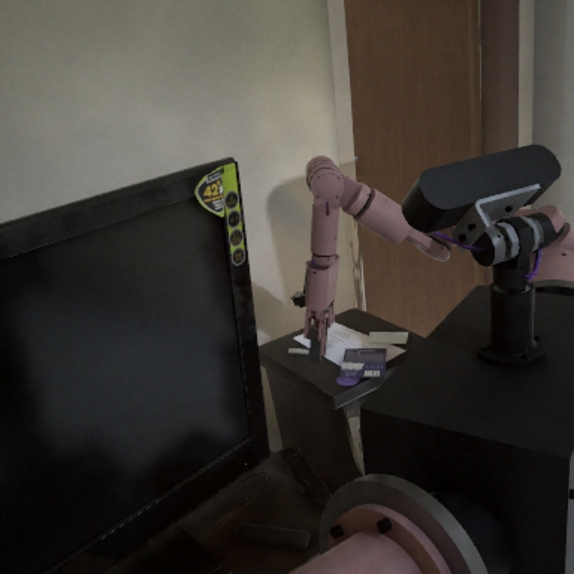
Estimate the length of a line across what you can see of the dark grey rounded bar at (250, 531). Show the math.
True size: about 6.4 cm
Endpoints: (237, 530), (270, 534)
Size in the image = sqrt((270 - 237)^2 + (534 - 530)^2) = 33 px
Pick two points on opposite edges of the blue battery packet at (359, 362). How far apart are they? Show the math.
True size: about 8.6 cm
Endpoints: (342, 362), (385, 362)
Size in the image = 385 - 342 = 43 px
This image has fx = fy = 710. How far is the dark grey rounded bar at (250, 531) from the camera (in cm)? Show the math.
Depth = focal length * true size / size in the image = 710 * 6.4 / 33 = 137.7 cm
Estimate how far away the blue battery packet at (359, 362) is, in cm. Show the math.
Depth = focal length * true size / size in the image = 710 * 8.6 / 43 = 142.0 cm
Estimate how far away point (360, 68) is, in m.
2.63
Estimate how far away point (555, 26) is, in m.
2.13
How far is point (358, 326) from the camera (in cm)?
159.0
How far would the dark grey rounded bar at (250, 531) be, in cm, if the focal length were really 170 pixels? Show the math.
Depth = focal length * true size / size in the image = 170 * 6.4 / 33 = 33.0 cm
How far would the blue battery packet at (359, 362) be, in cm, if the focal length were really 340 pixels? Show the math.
Depth = focal length * true size / size in the image = 340 * 8.6 / 43 = 68.0 cm
